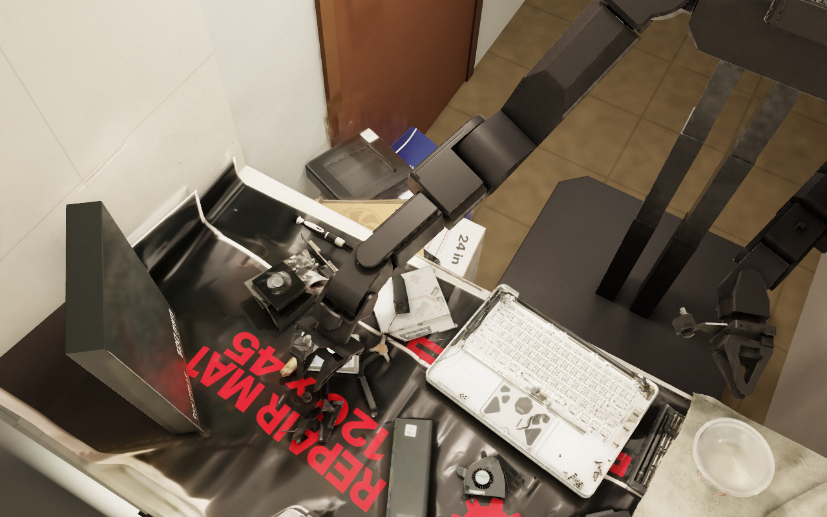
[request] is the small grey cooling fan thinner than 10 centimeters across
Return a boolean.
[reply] true
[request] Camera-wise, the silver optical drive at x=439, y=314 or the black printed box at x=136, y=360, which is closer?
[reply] the black printed box
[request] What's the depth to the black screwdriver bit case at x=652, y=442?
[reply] roughly 116.8 centimeters
